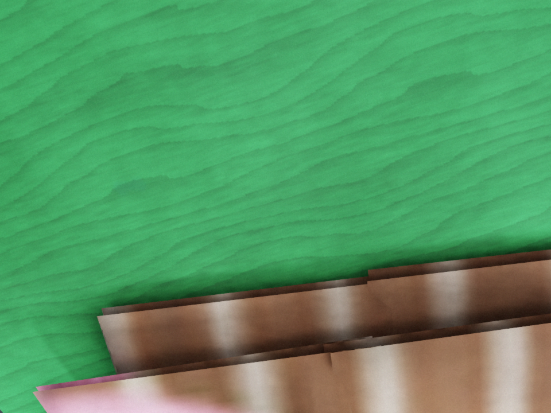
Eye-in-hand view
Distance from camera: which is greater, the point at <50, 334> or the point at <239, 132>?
the point at <50, 334>

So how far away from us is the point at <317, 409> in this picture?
0.159 m

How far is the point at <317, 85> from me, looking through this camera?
0.140 m

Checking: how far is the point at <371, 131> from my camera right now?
0.146 m

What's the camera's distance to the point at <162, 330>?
0.162 m

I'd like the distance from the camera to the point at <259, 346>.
0.165 m

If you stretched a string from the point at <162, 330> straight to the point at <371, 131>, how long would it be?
0.065 m

